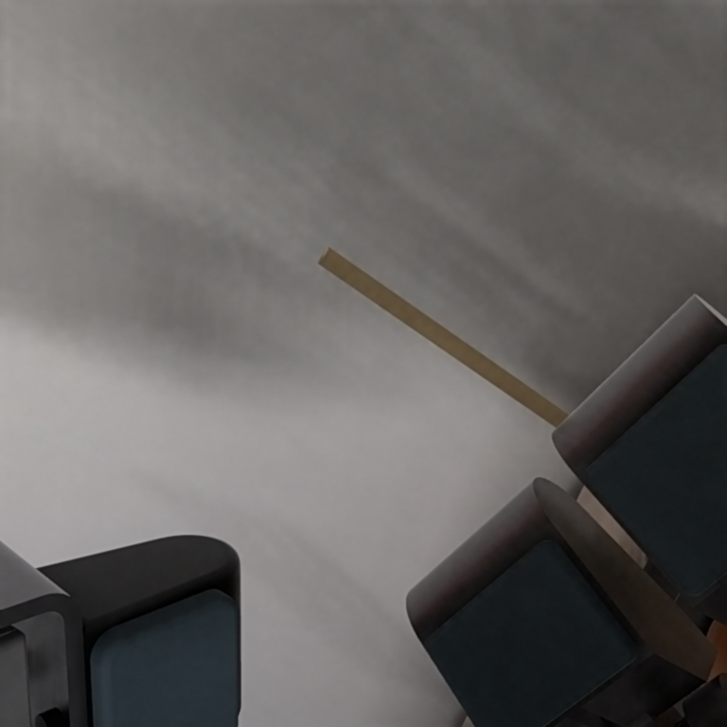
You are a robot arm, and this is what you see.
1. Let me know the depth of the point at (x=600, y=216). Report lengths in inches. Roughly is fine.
Roughly 8 inches.
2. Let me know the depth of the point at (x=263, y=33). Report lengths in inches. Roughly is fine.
Roughly 7 inches.
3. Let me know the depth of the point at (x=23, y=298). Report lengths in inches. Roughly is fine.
Roughly 8 inches.
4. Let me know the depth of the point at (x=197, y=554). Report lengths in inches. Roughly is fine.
Roughly 4 inches.
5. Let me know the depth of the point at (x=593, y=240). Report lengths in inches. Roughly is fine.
Roughly 8 inches.
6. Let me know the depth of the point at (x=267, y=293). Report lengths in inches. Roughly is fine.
Roughly 8 inches.
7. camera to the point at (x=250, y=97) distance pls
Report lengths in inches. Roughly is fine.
Roughly 7 inches.
